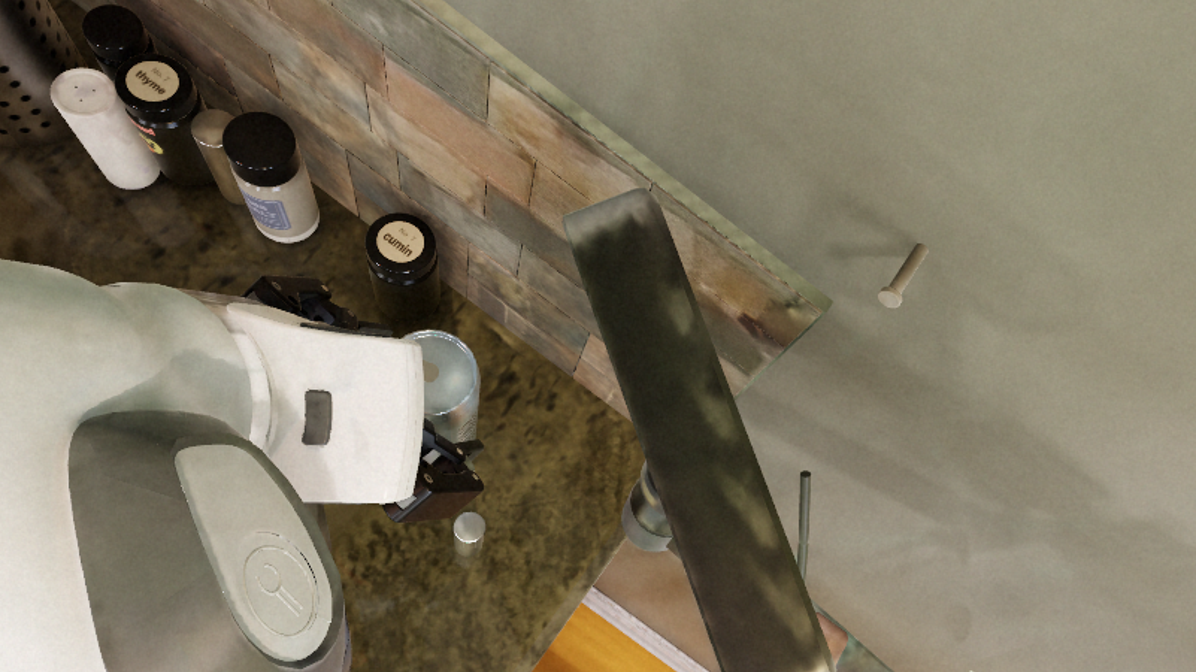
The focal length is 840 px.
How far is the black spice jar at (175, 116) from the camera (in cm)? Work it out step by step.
Real span: about 5.0 cm
Opposite edges: (141, 137), (203, 101)
Span in the image = sqrt((203 - 141)^2 + (137 - 101)^2) = 72 px
Distance = focal length * real span / span in the image = 840 * 5.0 / 72 = 58.3 cm
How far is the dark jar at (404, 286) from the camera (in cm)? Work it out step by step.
Real span: about 4.7 cm
Opposite edges: (373, 288), (440, 284)
Span in the image = sqrt((440 - 373)^2 + (288 - 284)^2) = 67 px
Distance = focal length * real span / span in the image = 840 * 4.7 / 67 = 58.9 cm
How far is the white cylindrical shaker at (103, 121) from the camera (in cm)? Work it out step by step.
Real span: about 9.3 cm
Opposite edges: (67, 70), (148, 184)
Span in the image = sqrt((148 - 67)^2 + (184 - 70)^2) = 140 px
Distance = focal length * real span / span in the image = 840 * 9.3 / 140 = 55.8 cm
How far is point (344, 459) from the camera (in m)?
0.315
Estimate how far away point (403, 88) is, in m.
0.472
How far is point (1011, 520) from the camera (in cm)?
48.9
